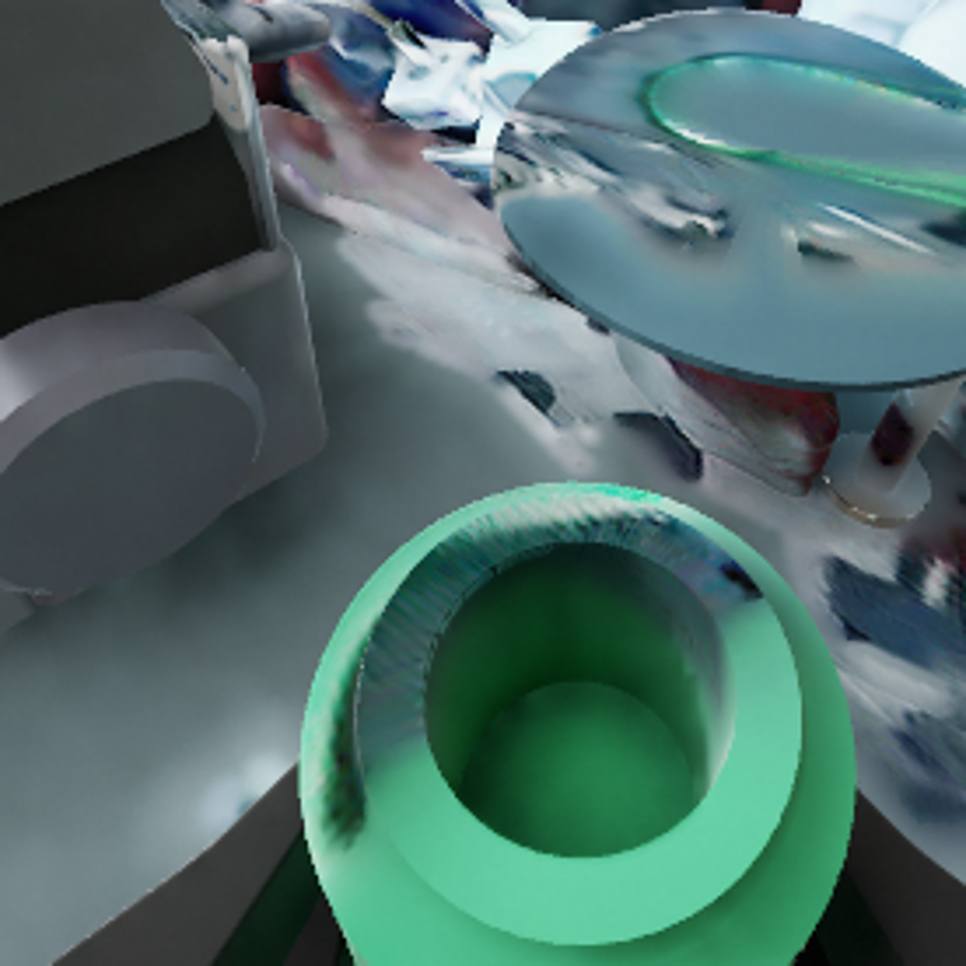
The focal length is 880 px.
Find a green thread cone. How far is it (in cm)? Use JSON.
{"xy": [600, 757], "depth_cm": 7.6}
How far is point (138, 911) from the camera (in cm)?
6.5
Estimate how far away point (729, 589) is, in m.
0.06
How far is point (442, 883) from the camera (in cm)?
4.8
